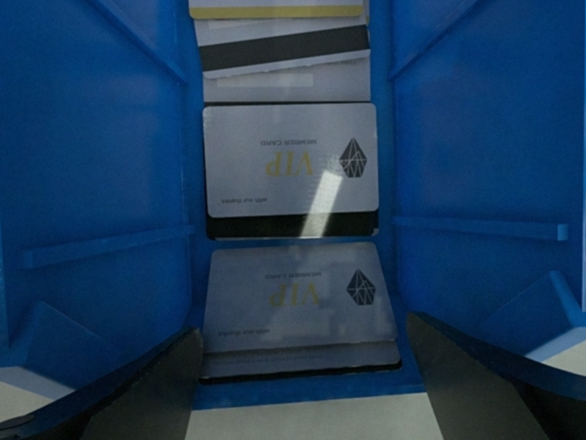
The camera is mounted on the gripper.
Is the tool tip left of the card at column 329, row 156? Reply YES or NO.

YES

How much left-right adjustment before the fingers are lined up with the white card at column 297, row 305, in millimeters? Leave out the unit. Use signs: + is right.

-1

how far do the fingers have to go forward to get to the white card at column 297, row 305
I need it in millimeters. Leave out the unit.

16

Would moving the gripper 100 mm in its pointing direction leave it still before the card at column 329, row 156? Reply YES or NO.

NO

